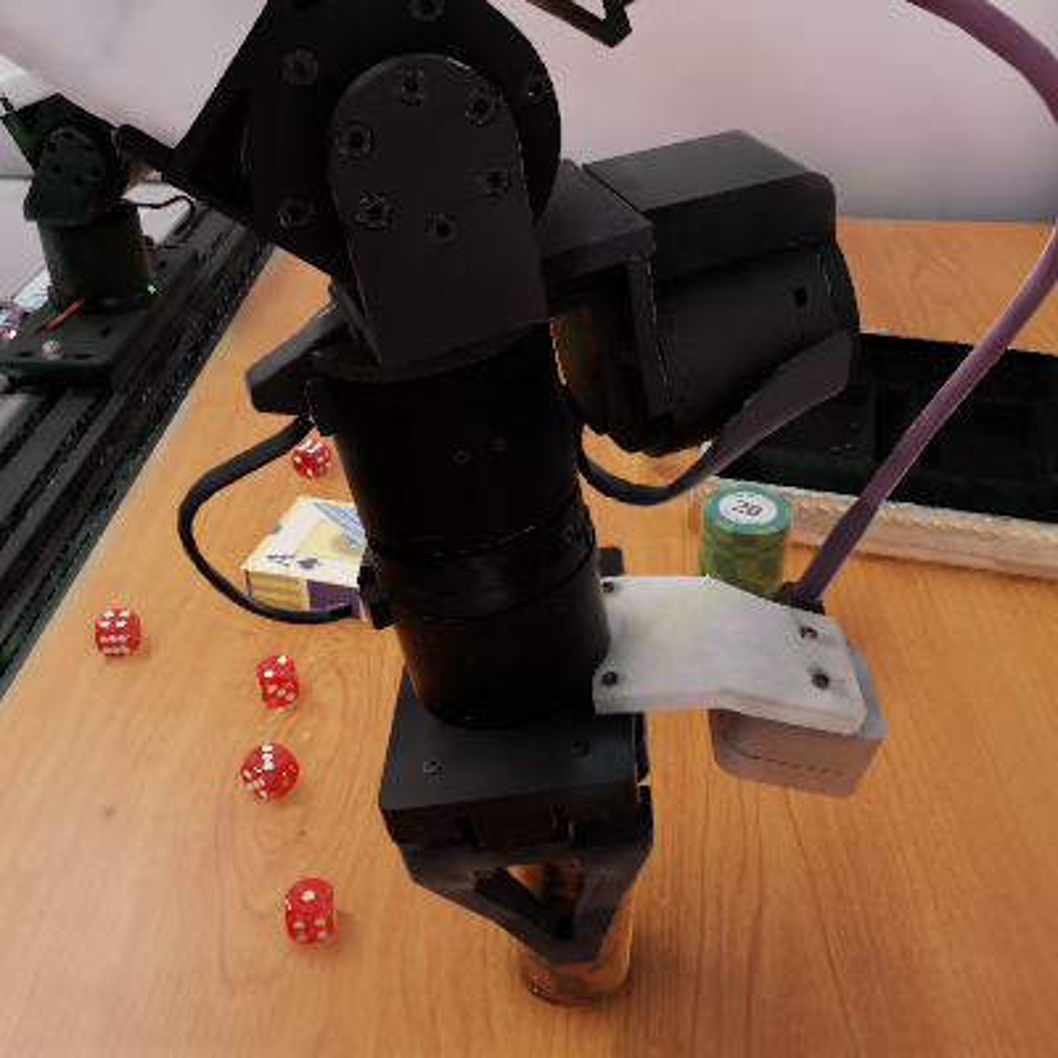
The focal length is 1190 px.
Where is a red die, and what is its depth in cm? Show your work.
Pixel: (302, 903)
Edges: (310, 878), (310, 944)
Apparent span = 944 - 878 = 66 px
True span ≈ 2.2 cm
Distance = focal length × true span / apparent span = 1190 × 2.2 / 66 = 39.7 cm
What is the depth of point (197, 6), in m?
0.191
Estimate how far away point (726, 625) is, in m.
0.324
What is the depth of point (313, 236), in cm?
22.0
